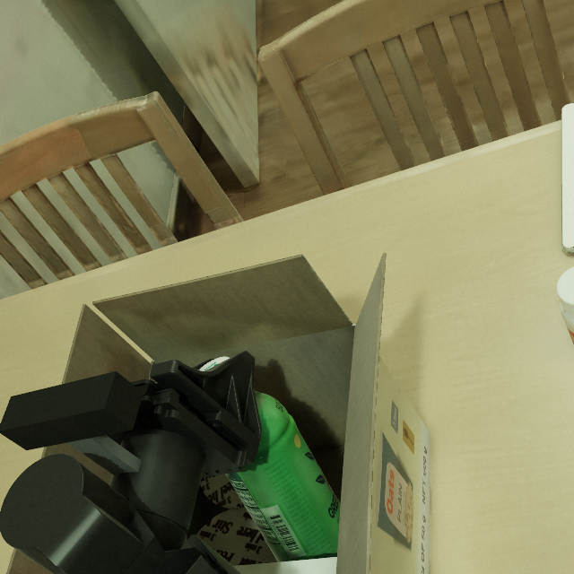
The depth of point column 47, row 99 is 6.6 ft.
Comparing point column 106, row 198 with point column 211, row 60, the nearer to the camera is point column 106, row 198.
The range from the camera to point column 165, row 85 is 8.5 ft.
